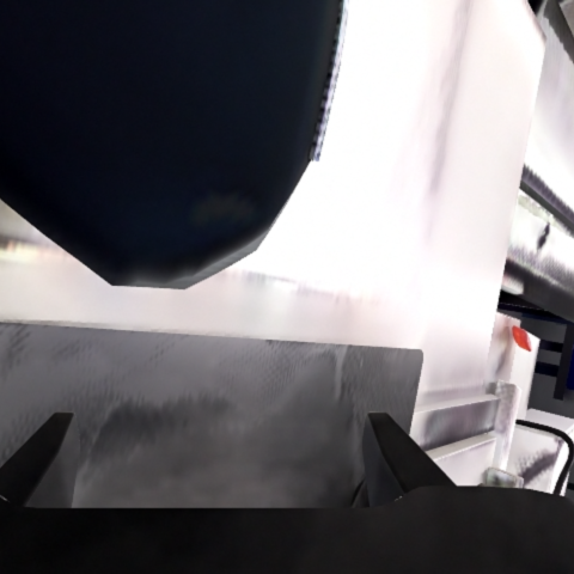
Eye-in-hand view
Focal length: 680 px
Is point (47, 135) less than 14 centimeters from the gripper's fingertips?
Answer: Yes
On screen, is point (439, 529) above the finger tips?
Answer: No
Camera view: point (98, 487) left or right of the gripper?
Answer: left
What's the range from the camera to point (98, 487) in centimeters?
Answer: 29.1
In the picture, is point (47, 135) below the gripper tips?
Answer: No
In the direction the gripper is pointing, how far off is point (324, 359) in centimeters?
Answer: 24.1
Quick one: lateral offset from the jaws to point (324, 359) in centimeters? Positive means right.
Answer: +6.4
